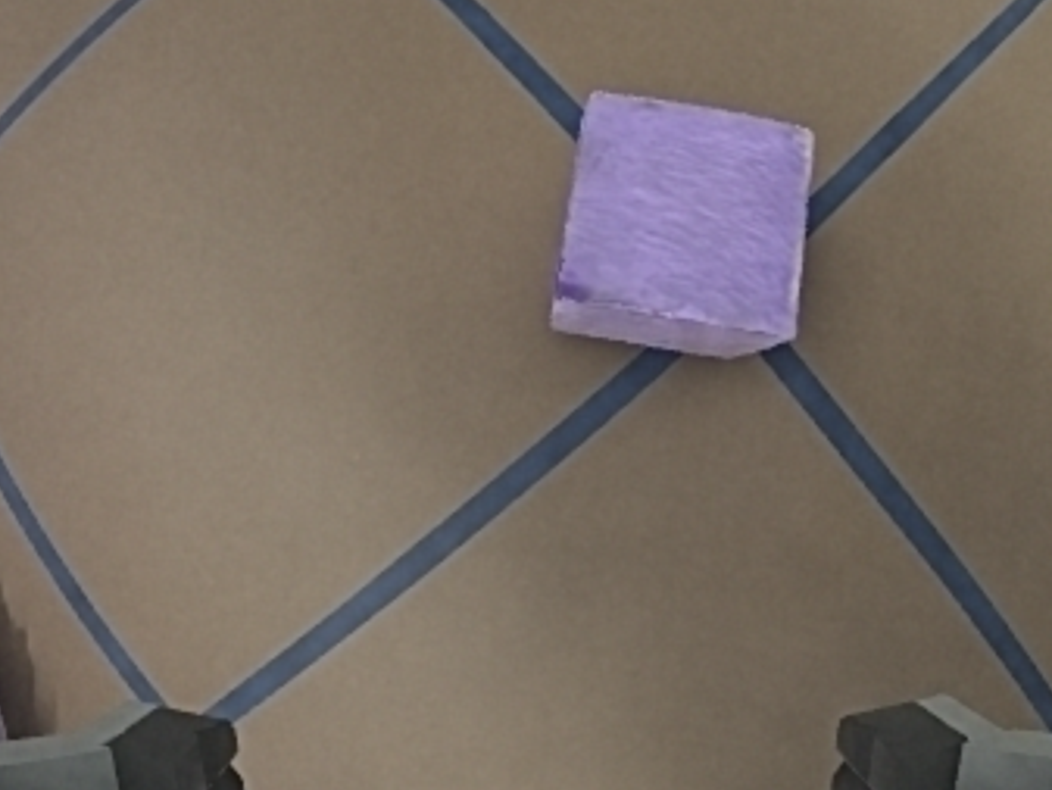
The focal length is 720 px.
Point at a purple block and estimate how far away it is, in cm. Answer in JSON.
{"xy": [707, 192], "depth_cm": 17.4}
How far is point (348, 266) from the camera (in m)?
0.23
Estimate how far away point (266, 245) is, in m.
0.23
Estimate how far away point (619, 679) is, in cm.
21.4
